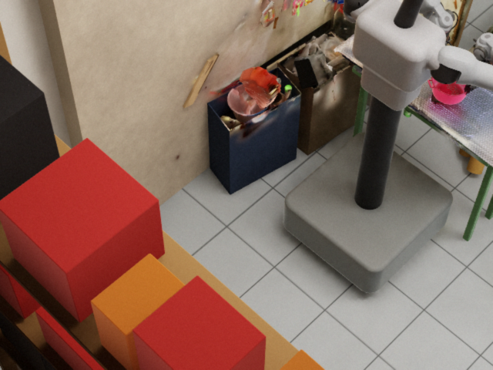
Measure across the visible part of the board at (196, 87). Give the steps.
Real size ≈ 26.7 cm
Opposite edges: (186, 107), (214, 54)
Size in pixels = √((214 - 186)² + (107 - 54)²) = 60 px
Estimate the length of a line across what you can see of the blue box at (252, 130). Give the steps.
Real size ≈ 50.9 cm
Opposite edges: (209, 154), (300, 104)
Size in pixels = √((300 - 209)² + (154 - 104)²) = 104 px
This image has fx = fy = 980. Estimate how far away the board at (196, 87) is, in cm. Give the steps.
Depth = focal length × real size / size in pixels = 980 × 26.7 / 60 = 436.1 cm
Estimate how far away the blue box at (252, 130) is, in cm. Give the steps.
Depth = focal length × real size / size in pixels = 980 × 50.9 / 104 = 479.6 cm
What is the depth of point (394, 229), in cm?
433.7
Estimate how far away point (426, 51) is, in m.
3.460
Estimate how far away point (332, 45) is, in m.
4.658
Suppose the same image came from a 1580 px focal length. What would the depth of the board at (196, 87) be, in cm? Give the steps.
Depth = focal length × real size / size in pixels = 1580 × 26.7 / 60 = 703.1 cm
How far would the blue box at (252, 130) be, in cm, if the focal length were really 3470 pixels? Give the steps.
Depth = focal length × real size / size in pixels = 3470 × 50.9 / 104 = 1698.3 cm
